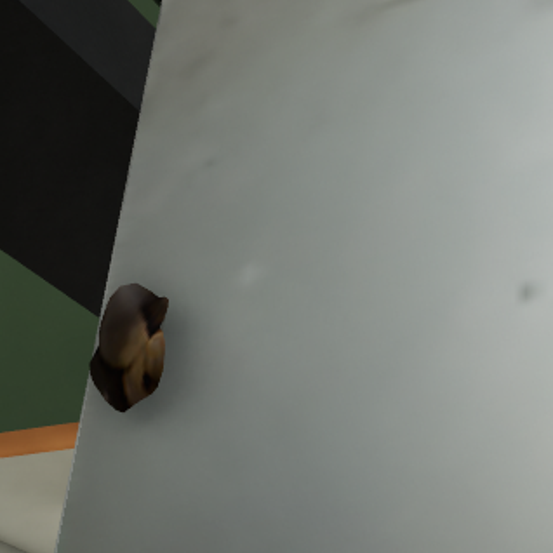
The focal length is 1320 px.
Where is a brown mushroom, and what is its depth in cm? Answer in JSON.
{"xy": [126, 319], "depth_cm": 36.9}
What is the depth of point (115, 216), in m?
0.897
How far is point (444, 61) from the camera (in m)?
0.383
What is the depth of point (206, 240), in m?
0.386
